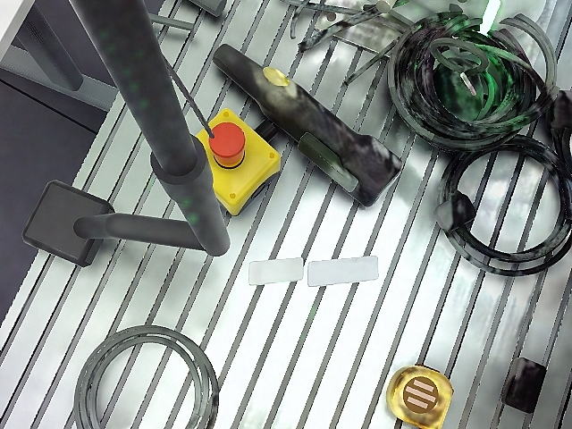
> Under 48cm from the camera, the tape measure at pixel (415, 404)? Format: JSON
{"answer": false}
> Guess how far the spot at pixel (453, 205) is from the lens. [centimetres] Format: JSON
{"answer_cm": 69.5}
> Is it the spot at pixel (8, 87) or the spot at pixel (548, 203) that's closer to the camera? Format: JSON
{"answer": "spot at pixel (548, 203)"}
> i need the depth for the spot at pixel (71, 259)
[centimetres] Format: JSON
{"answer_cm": 66.4}
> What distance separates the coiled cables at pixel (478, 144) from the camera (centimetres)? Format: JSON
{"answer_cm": 70.2}
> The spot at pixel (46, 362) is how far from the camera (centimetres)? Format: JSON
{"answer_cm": 66.8}
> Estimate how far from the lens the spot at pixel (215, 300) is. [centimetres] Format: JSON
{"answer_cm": 68.8}
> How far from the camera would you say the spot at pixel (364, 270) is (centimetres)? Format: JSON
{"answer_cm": 68.4}
